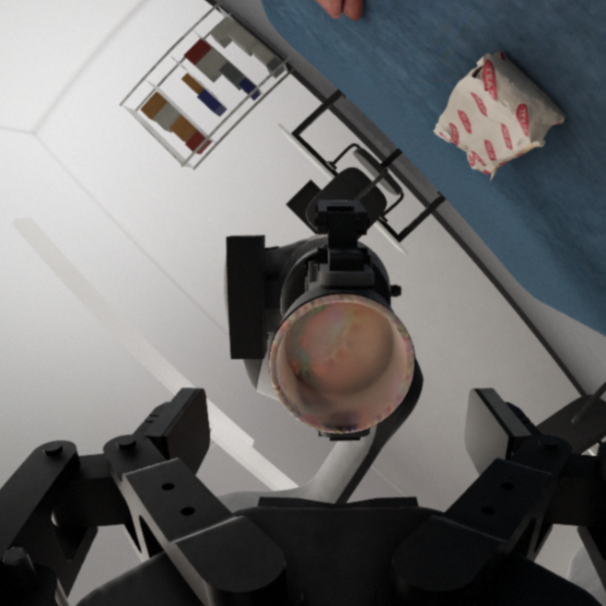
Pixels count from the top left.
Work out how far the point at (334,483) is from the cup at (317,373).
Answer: about 27.4 cm
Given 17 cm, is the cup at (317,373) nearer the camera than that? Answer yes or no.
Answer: no
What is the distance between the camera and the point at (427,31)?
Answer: about 32.0 cm
